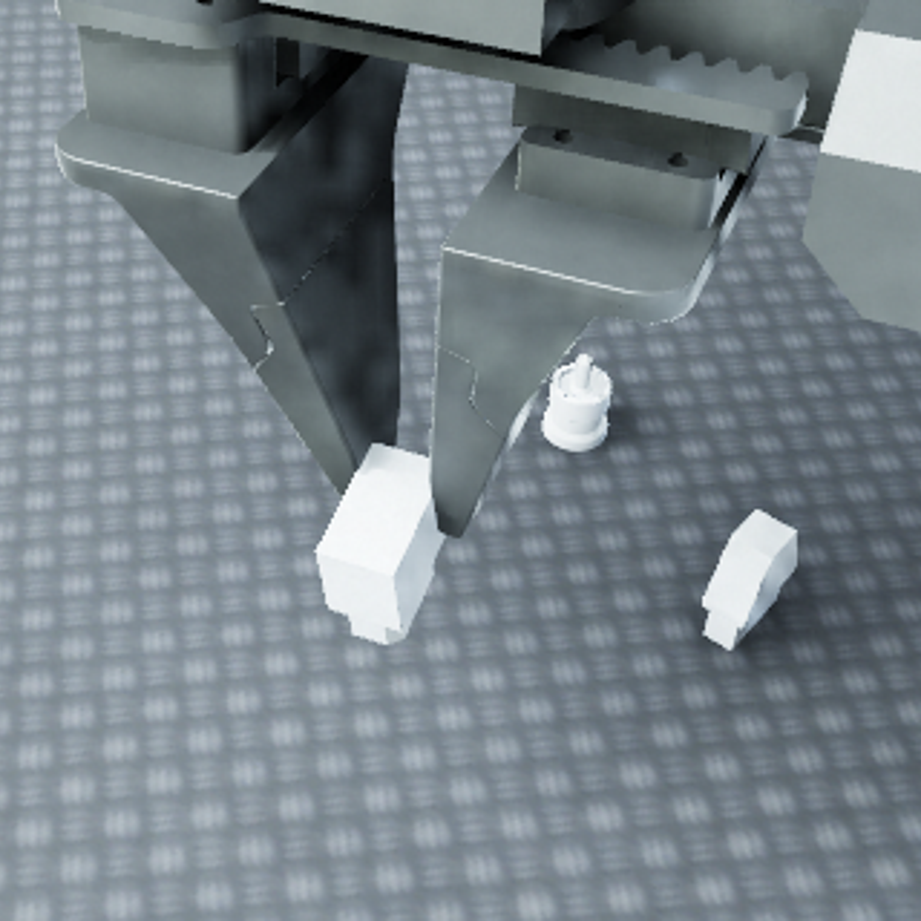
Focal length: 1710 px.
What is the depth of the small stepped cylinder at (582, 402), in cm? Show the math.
Actual size ≈ 1.3 cm
Edge pixels: (550, 399), (607, 406)
Size in the image = √((607 − 550)² + (406 − 399)²) = 57 px
Depth = focal length × actual size / size in the image = 1710 × 1.3 / 57 = 39.0 cm
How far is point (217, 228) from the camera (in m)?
0.215
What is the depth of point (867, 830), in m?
0.322
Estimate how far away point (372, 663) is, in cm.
35.0
